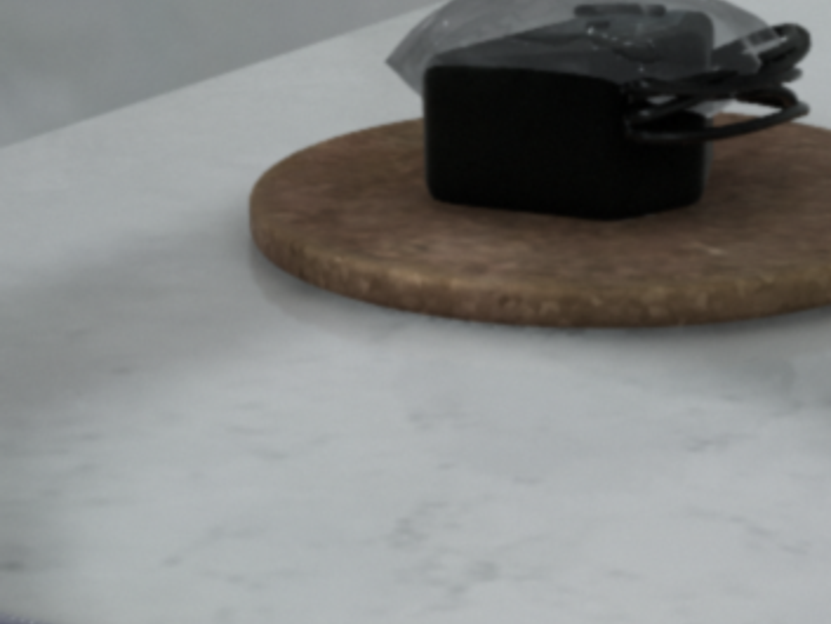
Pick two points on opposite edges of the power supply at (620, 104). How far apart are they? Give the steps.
Real span ≈ 10.0 cm
Edge pixels: (403, 80), (783, 122)
Span in pixels = √((783 - 403)² + (122 - 80)²) = 382 px
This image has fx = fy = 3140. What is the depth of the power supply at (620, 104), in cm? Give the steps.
Distance = focal length × real span / span in pixels = 3140 × 10.0 / 382 = 82.2 cm
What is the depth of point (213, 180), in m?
0.876
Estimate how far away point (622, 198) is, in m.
0.798
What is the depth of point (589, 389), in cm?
71.0
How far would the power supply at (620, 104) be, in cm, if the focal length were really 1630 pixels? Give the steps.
Distance = focal length × real span / span in pixels = 1630 × 10.0 / 382 = 42.7 cm
